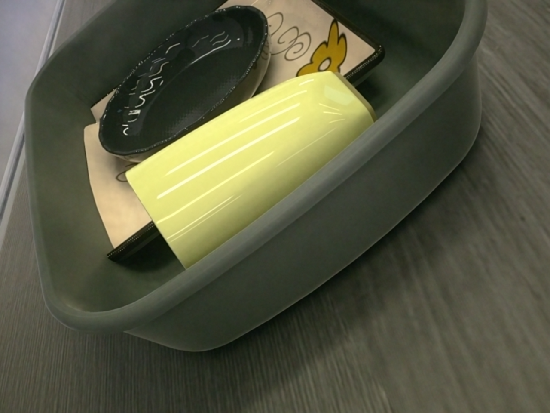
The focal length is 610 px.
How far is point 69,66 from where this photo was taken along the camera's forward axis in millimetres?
518

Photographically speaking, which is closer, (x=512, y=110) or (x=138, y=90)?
(x=512, y=110)

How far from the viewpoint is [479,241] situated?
0.891 ft

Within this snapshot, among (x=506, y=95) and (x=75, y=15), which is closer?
(x=506, y=95)

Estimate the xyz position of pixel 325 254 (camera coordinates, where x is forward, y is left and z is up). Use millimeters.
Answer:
(276, -23, -22)

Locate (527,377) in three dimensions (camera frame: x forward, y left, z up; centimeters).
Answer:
(22.5, -9.3, -6.3)

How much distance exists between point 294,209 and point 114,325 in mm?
89

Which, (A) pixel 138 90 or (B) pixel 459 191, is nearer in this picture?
(B) pixel 459 191

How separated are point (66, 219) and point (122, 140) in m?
0.116

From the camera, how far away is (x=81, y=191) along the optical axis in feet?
1.362

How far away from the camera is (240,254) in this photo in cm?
24.0

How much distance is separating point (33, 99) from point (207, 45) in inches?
5.65

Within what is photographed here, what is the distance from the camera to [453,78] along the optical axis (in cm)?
24.0

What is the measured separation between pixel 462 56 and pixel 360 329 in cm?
12.5

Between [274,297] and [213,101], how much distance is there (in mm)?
206

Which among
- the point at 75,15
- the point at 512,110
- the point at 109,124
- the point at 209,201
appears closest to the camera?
the point at 209,201

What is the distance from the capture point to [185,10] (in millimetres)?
533

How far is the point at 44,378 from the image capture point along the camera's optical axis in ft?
1.238

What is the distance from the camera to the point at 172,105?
1.568 ft

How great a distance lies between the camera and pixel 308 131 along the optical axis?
0.885 feet

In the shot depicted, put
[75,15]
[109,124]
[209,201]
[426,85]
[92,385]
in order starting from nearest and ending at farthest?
[426,85] → [209,201] → [92,385] → [109,124] → [75,15]

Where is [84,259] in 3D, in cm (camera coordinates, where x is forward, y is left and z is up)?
(33.9, 10.6, -2.9)

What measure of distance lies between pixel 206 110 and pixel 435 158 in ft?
0.694
